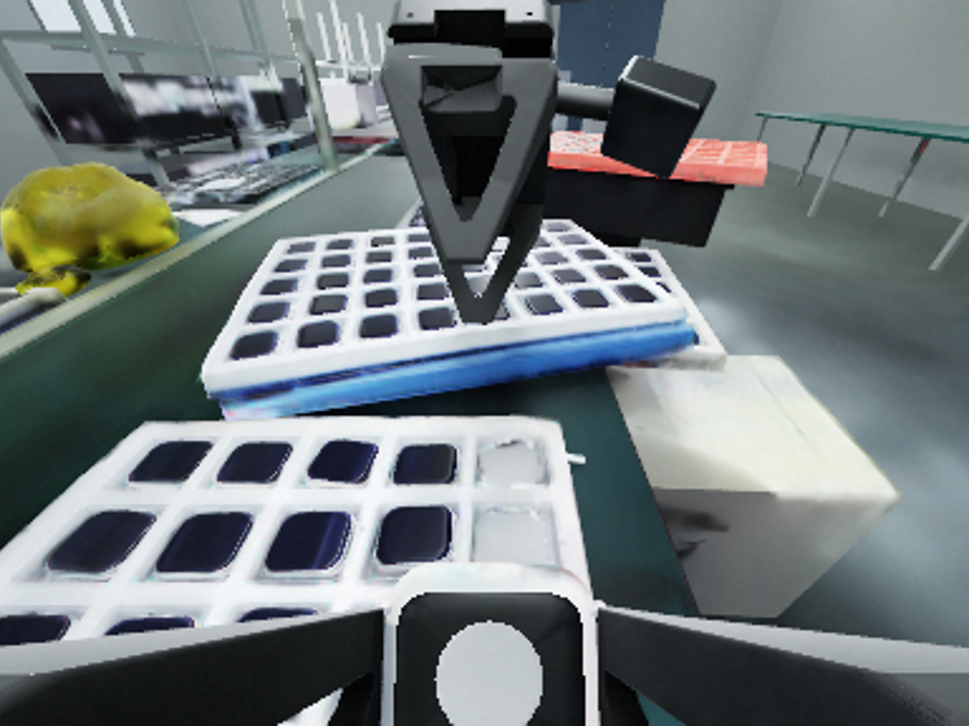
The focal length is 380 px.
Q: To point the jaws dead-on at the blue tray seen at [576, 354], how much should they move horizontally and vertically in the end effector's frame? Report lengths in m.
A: Right by 0.079 m, up by 0.116 m
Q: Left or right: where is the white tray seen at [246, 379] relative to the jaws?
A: Left
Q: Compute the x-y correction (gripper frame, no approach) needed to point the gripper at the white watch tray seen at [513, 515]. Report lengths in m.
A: Right by 0.010 m, down by 0.013 m
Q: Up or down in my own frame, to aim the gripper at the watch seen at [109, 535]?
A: Down
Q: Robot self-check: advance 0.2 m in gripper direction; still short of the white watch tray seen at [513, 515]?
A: No
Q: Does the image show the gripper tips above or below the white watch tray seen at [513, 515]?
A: Below
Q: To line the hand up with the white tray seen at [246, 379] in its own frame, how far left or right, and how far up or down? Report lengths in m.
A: Left by 0.217 m, up by 0.084 m
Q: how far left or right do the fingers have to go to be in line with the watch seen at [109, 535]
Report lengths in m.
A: Left by 0.224 m
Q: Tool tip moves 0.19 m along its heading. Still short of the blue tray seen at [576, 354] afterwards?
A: Yes
